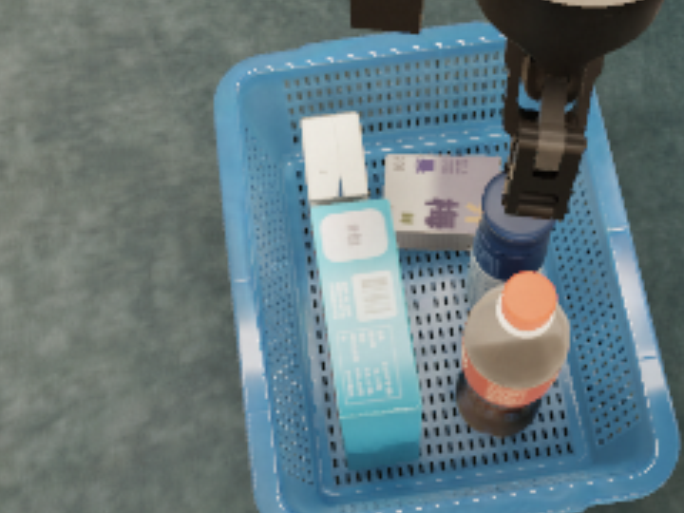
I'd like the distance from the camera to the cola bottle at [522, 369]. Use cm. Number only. 68.3
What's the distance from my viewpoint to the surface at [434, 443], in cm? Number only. 85.3
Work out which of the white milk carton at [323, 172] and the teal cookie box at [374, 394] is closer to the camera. teal cookie box
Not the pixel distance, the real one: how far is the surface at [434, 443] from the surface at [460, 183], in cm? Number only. 19.0
